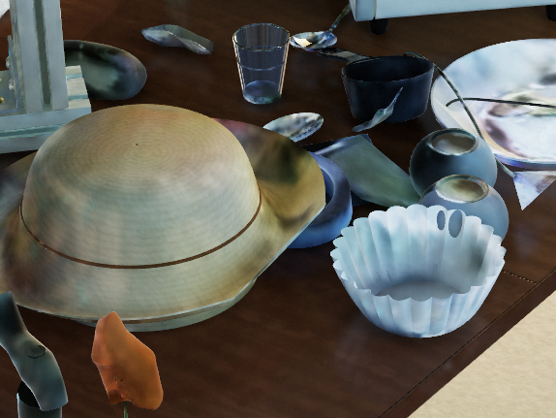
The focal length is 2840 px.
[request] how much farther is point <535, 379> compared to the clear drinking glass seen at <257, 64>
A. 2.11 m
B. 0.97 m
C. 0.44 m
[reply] B
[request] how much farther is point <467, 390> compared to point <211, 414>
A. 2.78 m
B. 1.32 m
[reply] B
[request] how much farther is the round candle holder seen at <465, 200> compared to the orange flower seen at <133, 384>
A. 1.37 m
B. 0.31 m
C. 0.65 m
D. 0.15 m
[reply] B
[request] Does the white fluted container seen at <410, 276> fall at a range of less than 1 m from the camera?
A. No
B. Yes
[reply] A
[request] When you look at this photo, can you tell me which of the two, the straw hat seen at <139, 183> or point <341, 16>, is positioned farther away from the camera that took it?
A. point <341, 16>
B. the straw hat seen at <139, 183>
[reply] A
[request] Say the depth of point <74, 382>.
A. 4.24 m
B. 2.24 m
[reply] B
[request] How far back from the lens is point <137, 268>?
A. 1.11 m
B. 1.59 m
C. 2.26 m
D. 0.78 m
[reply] C
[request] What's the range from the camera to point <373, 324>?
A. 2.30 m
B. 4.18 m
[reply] A
